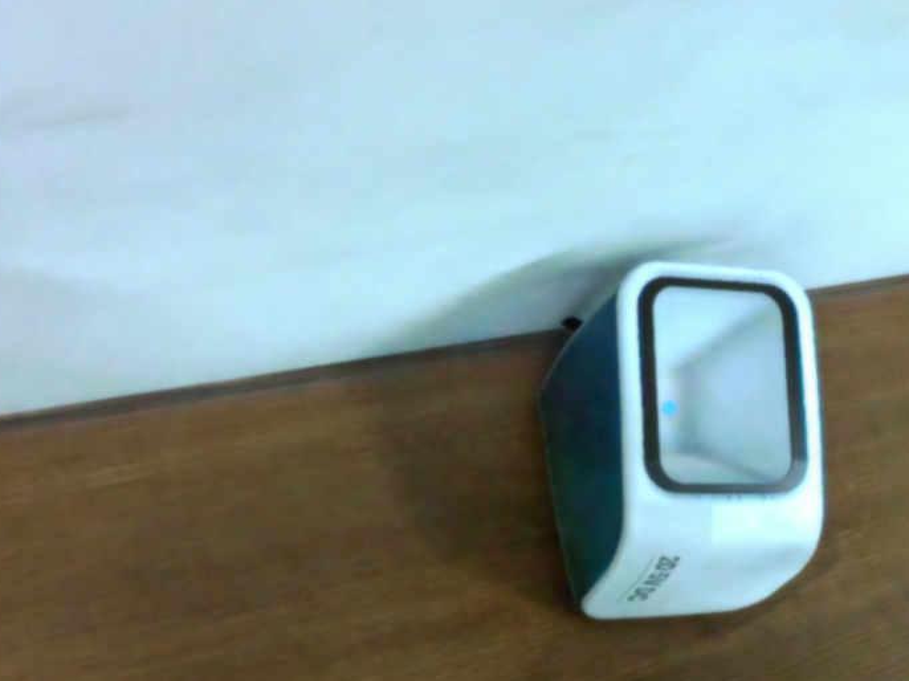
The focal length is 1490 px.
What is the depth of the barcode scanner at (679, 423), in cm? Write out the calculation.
Physical size ≈ 13.6 cm
Endpoints: (668, 262), (692, 613)
Apparent size = √((692 - 668)² + (613 - 262)²) = 352 px
Depth = focal length · physical size / apparent size = 1490 · 13.6 / 352 = 57.6 cm
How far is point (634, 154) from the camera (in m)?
0.509
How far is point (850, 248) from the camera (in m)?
0.683
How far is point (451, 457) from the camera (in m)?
0.575
